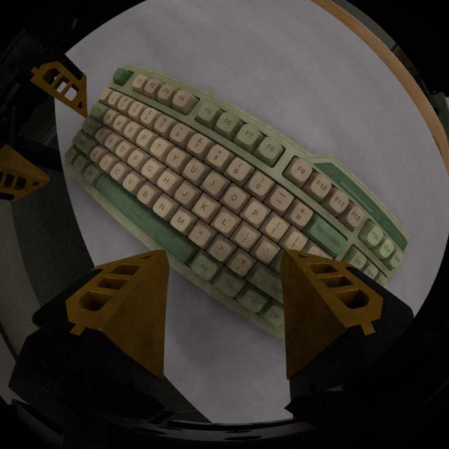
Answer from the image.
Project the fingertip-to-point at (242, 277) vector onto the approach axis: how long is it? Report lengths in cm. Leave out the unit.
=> 3.4
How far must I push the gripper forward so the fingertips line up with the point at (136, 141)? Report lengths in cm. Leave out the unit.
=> 9.2
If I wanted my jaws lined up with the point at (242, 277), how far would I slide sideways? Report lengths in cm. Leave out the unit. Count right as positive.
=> 1.5
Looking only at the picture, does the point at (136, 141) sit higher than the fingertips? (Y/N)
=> Y
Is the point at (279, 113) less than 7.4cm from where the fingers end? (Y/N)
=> N
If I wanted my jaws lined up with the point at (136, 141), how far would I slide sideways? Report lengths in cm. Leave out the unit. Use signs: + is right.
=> -7.8
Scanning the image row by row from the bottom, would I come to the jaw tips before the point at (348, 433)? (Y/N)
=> N
